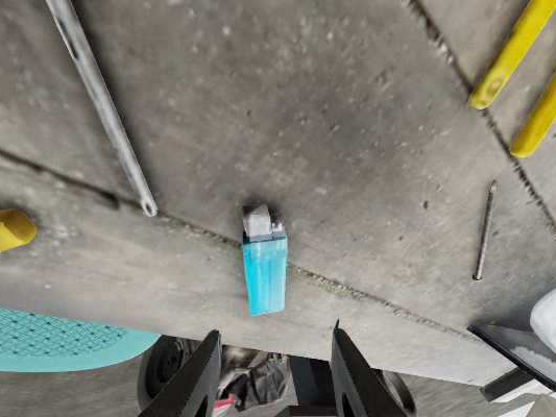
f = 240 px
Q: What depth does the camera see the blue lighter at (265,244) at?
A: 0.123 m
Q: Work out how far the thin grey metal rod at (107,119) is from the camera's viewpoint.
A: 0.088 m
Q: Which one's further back, the long thin nail at (488,221) or pixel (20,237)?
A: the long thin nail at (488,221)
Q: Tell me the distance from the camera to pixel (263,399).
A: 0.952 m
Q: i need the depth for pixel (61,366)
A: 0.389 m
Q: Looking at this photo, what's the depth of pixel (215,345)?
A: 0.084 m
